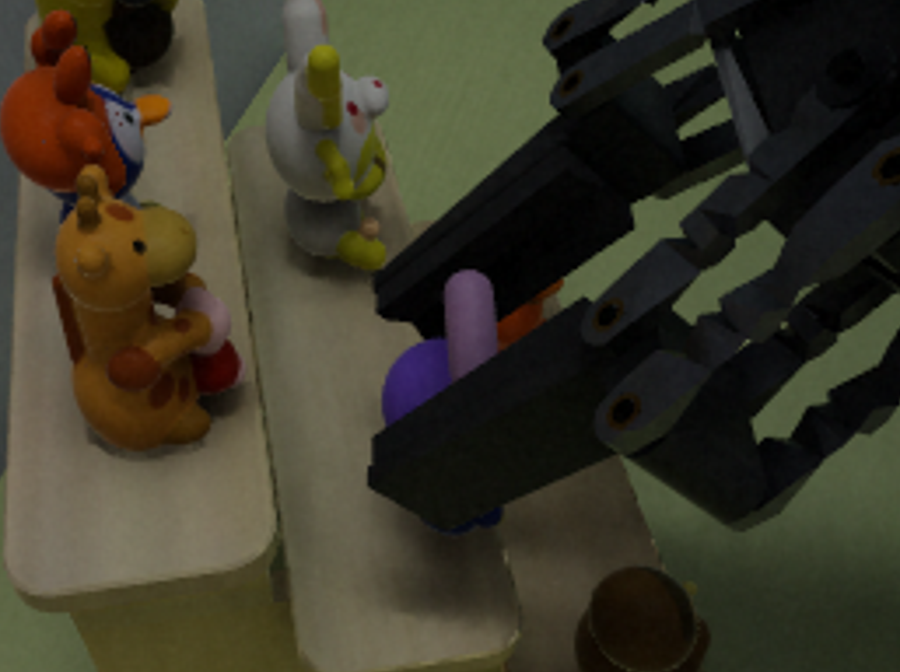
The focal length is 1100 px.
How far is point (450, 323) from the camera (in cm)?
21.8
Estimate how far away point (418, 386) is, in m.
0.225
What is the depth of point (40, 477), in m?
0.215
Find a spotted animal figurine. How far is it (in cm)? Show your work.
Pixel: (145, 253)
Edge pixels: (59, 319), (210, 291)
Apparent size = sqrt((210 - 59)^2 + (319 - 291)^2) = 154 px
Actual size ≈ 2.8 cm
Depth = focal length * actual size / apparent size = 1100 * 2.8 / 154 = 20.0 cm
